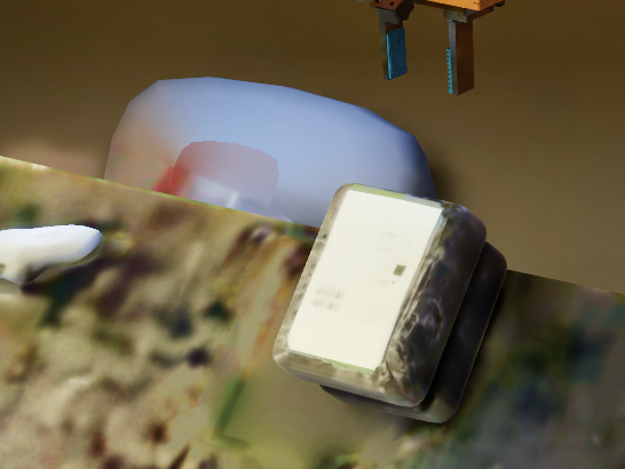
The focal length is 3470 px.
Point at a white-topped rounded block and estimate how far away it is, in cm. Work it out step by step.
Pixel: (402, 239)
Opposite edges: (342, 390), (416, 195)
Apparent size = sqrt((416 - 342)^2 + (390 - 195)^2) = 209 px
True size: about 18.2 cm
Distance = focal length * true size / apparent size = 3470 * 18.2 / 209 = 302.2 cm
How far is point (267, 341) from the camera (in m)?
3.191
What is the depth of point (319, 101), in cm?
413.6
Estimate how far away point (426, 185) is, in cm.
406.9
